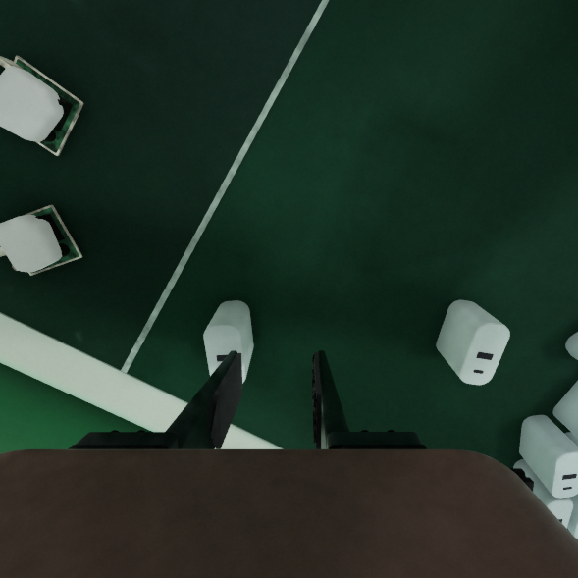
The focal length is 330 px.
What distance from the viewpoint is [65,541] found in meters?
0.06

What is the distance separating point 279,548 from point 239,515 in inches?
0.40

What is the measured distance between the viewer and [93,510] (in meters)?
0.07

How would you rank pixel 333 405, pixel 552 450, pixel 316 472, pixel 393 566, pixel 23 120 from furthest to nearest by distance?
pixel 552 450
pixel 23 120
pixel 333 405
pixel 316 472
pixel 393 566

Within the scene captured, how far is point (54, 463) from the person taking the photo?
0.08 metres

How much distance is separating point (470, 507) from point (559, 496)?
0.29 m

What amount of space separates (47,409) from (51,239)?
15.5 cm

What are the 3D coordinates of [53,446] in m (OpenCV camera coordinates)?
(-0.202, 0.136, 0.301)

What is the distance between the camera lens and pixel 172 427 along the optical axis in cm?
11.3

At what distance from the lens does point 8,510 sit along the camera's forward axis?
0.219 ft

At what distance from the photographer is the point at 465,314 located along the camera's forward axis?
22.5cm

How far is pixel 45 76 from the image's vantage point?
20.1cm

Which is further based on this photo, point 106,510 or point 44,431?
point 44,431

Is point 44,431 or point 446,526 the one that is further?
point 44,431

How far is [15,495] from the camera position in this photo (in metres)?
0.07

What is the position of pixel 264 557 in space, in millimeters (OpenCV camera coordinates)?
(-4, 43, 54)
